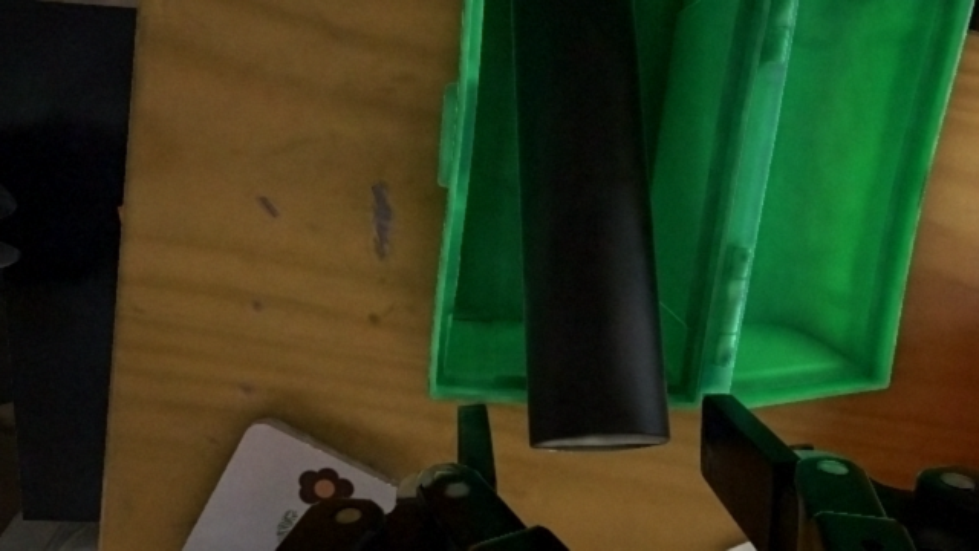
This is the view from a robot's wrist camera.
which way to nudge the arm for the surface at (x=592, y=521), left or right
right
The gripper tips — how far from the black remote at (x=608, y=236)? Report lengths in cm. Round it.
5 cm
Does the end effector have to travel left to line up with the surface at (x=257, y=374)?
yes
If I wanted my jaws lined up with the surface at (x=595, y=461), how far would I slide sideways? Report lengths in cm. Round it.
right: 2 cm
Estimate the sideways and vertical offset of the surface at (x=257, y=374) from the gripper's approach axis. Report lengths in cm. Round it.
left: 11 cm, then down: 1 cm
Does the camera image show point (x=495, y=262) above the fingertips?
yes
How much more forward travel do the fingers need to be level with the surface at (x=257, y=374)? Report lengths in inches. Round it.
3 in
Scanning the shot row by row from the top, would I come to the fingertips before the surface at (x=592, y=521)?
yes
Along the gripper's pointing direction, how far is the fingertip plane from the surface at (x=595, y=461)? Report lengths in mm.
78 mm
